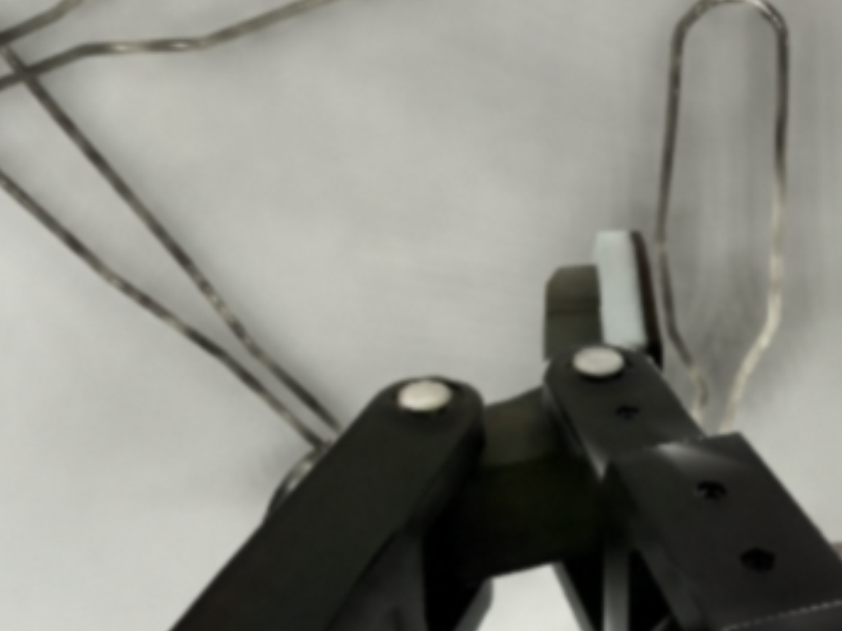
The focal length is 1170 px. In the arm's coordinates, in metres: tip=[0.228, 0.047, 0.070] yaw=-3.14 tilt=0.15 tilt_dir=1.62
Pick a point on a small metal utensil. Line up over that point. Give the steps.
Small metal utensil: pixel (781, 158)
Going straight down, the gripper lands at: (751, 210)
Gap right in the image ≈ 0.003 m
Gap up in the image ≈ 0.012 m
Image right, in the arm's axes = (cos(yaw), sin(yaw)) = (cos(-3.14), sin(-3.14)) = (-1.000, -0.002)
Image up, in the arm's axes = (-sin(yaw), cos(yaw)) = (0.002, -1.000)
Move = gap right × image right + gap up × image up = 0.003 × (-1.000, -0.002) + 0.012 × (0.002, -1.000) = (-0.003, -0.012) m
New position = tip + move = (0.228, 0.047) + (-0.003, -0.012) = (0.225, 0.035) m
Length of the move = √((-0.003)² + (-0.012)²) = 0.012 m
Already lined up (within 0.02 m)? 0.012 < 0.02, so yes
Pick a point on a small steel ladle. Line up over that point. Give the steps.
Small steel ladle: pixel (268, 396)
Going straight down, the gripper lands at: (751, 210)
Gap right in the image ≈ -0.083 m
Gap up in the image ≈ -0.034 m
Image right, in the arm's axes = (cos(yaw), sin(yaw)) = (cos(-3.14), sin(-3.14)) = (-1.000, -0.002)
Image up, in the arm's axes = (-sin(yaw), cos(yaw)) = (0.002, -1.000)
Move = gap right × image right + gap up × image up = -0.083 × (-1.000, -0.002) + (-0.034) × (0.002, -1.000) = (0.083, 0.034) m
New position = tip + move = (0.228, 0.047) + (0.083, 0.034) = (0.311, 0.081) m
Length of the move = √(0.083² + 0.034²) = 0.090 m
Already lined up (within 0.02 m)? 0.090 ≥ 0.02, so no
